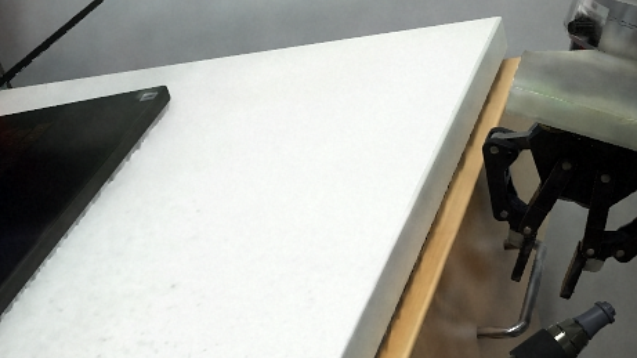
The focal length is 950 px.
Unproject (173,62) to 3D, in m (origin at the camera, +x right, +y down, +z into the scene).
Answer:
(-0.155, -0.124, 1.010)

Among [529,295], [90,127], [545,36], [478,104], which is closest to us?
[529,295]

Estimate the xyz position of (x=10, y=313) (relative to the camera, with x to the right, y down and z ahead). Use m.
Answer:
(-0.187, 0.082, 0.574)

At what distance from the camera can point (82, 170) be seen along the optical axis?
70.3 centimetres

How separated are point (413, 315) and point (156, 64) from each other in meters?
0.580

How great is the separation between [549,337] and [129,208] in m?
0.371

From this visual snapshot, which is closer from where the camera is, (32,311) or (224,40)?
(32,311)

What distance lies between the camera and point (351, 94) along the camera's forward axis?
0.731 meters

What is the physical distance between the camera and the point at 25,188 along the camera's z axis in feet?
2.304

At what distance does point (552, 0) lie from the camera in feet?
2.769

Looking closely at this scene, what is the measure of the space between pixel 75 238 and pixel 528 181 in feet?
1.207

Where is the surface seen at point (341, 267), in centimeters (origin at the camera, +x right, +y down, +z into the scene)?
(1.3, 4.8, 51.6)

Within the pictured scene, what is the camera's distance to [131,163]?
73.1 centimetres

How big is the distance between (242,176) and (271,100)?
0.130m

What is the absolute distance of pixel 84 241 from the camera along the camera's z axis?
2.078 ft

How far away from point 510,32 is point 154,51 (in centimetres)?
37.9

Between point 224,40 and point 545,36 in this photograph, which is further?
point 224,40

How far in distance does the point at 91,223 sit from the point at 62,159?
99 millimetres

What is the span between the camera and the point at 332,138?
668 mm

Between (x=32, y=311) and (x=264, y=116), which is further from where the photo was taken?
(x=264, y=116)

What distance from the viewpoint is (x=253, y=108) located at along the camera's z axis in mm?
763

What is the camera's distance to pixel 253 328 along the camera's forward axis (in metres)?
0.487

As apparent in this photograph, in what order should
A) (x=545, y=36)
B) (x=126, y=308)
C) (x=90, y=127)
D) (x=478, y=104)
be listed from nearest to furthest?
(x=126, y=308), (x=478, y=104), (x=90, y=127), (x=545, y=36)
